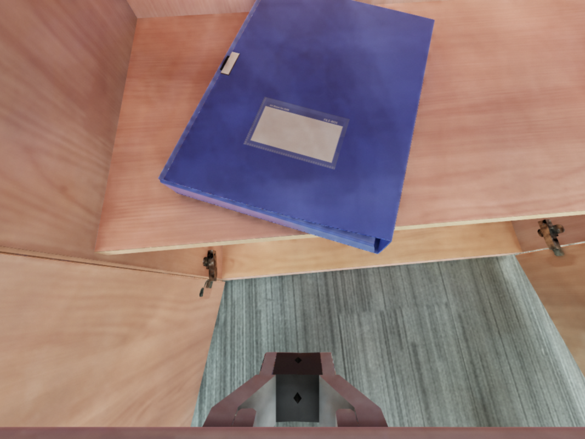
> Determine whether the blue folder near (x=312, y=133) is located at a distance greater than 50 cm from the camera.
Nope
> Is the point at (x=222, y=266) nearer the camera than the point at (x=71, y=328) is?
Nope
> how far away is the blue folder near (x=312, y=133) from the point at (x=1, y=420)
Use cm.
Roughly 35.6 cm
> the point at (x=263, y=118) vs the point at (x=527, y=254), which is further away
The point at (x=527, y=254)
